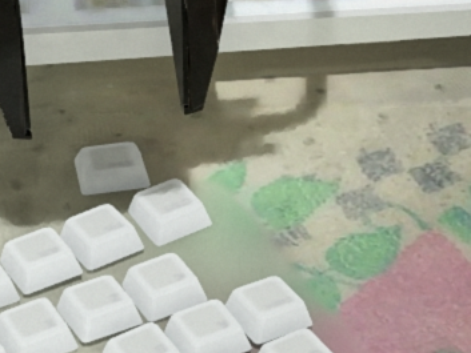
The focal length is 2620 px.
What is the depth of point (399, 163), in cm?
67.0
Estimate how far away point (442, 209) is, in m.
0.657
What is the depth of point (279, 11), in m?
0.682
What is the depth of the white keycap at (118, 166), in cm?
65.5
